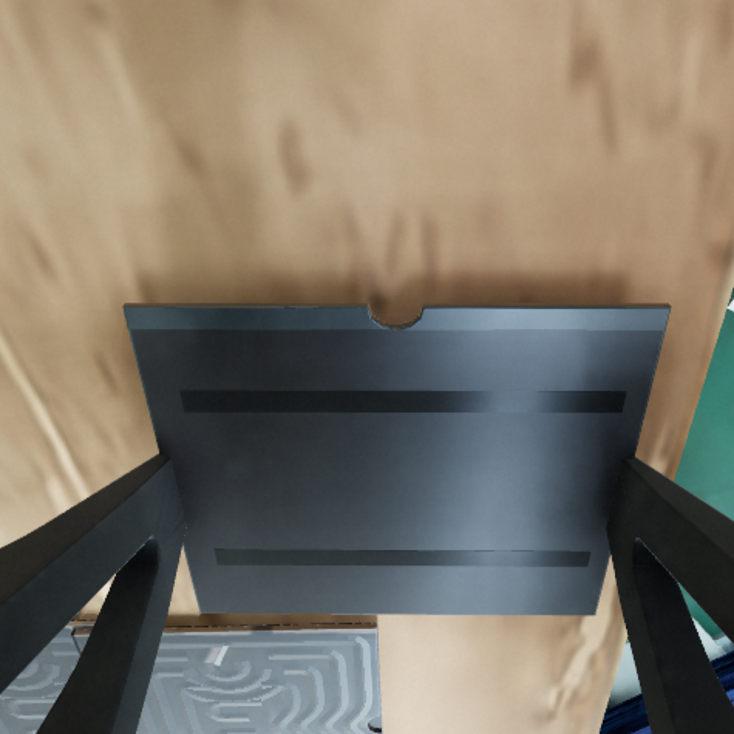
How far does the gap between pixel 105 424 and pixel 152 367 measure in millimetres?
31

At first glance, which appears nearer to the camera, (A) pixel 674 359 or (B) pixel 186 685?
(A) pixel 674 359

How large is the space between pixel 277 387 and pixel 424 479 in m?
0.030

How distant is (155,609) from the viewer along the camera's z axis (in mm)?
107

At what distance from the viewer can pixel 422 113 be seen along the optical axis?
0.093 m

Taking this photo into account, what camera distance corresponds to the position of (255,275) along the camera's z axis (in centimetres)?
10.8

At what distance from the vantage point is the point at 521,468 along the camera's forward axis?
110mm

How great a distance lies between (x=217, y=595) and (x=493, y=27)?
0.364 ft

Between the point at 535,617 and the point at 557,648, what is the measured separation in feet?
0.042

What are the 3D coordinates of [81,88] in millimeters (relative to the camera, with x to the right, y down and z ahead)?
(-40, -39, 94)

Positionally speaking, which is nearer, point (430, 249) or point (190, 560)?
point (430, 249)

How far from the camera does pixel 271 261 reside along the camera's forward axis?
10.7 cm

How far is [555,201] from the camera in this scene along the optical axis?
9.9 centimetres

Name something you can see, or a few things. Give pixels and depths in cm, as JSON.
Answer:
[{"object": "grey plate", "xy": [436, 512], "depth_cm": 11.6}]

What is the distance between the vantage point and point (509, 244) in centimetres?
10.3

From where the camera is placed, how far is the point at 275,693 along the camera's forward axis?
0.164m

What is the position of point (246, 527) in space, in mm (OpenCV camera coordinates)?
(-22, 29, 121)

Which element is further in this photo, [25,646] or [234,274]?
[234,274]
